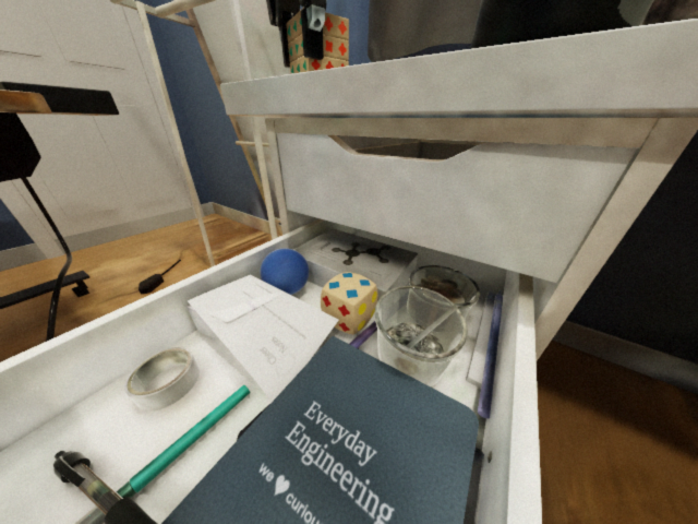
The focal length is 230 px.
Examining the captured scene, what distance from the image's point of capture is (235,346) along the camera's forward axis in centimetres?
21.6

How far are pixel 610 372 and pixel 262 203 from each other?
6.264 ft

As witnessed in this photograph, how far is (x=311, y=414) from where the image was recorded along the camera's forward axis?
0.163 metres

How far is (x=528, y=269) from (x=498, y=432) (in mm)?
131

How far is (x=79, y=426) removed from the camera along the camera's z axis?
0.588ft

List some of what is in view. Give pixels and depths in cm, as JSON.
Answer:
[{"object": "closed top drawer", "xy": [402, 185], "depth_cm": 22.7}, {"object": "small wooden cube", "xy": [352, 307], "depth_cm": 23.0}, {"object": "clear round container", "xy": [422, 310], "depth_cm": 24.2}, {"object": "white stationery", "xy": [295, 326], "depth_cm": 23.6}, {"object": "black gel pen", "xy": [77, 472], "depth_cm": 14.4}]

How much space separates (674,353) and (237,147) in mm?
2219

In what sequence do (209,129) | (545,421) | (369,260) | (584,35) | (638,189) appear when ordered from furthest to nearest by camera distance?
(209,129) > (545,421) > (369,260) > (638,189) > (584,35)

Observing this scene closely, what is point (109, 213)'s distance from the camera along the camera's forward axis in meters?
1.507

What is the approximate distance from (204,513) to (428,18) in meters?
0.979

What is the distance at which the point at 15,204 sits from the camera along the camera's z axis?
3.925 ft

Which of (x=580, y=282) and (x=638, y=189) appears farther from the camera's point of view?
(x=580, y=282)

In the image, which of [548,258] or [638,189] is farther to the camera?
[548,258]

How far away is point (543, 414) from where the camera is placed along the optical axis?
65.3 centimetres

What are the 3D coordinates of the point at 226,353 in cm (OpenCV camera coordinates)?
(-12.9, 9.6, 23.7)

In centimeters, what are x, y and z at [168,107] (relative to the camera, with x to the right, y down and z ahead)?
(-63.2, -54.0, 78.9)

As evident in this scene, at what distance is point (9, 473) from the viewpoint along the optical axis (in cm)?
15.5

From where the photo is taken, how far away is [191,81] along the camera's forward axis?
1503 millimetres
